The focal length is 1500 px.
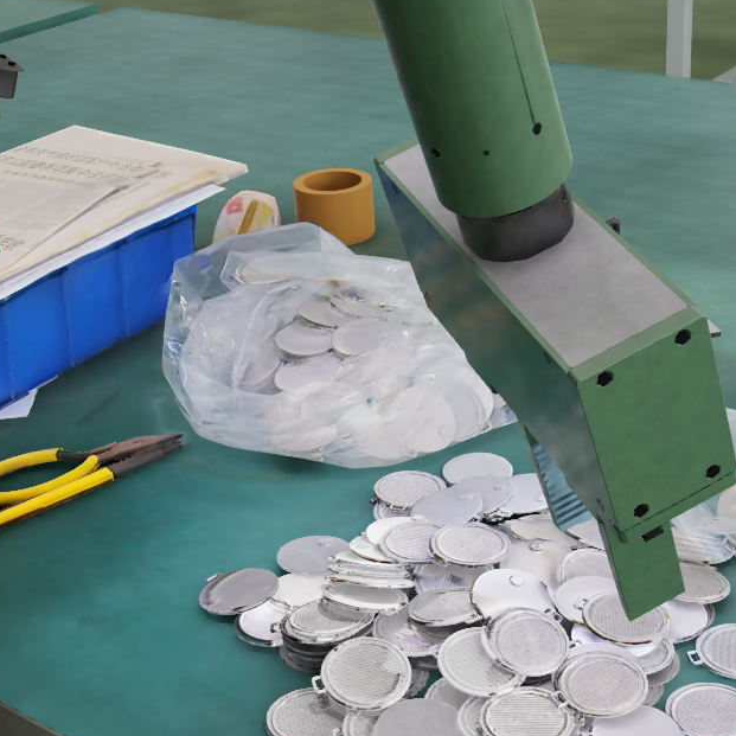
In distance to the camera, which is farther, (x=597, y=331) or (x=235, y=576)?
(x=235, y=576)

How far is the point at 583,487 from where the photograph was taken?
1.550ft

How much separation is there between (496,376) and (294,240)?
1.663 feet

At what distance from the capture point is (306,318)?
37.95 inches

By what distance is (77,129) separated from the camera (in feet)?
4.003

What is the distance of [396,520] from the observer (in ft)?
2.661

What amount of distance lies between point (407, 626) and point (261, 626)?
0.074m

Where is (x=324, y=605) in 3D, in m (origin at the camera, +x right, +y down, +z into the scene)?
(-0.022, 0.117, 0.740)

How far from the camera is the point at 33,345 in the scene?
39.21 inches

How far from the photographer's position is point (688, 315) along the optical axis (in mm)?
423

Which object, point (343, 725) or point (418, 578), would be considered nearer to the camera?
point (343, 725)

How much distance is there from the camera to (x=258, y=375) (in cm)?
94.3

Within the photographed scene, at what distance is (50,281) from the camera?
98.7 centimetres

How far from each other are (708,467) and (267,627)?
34.2cm

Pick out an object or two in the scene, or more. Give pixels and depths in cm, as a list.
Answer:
- white paper sheets (194, 196): 106.9 cm
- metal disc (364, 543): 78.8 cm

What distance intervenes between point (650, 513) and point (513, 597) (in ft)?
0.900

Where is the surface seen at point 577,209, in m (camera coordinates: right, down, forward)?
(0.067, -0.050, 0.476)

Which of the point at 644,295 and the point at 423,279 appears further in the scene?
the point at 423,279
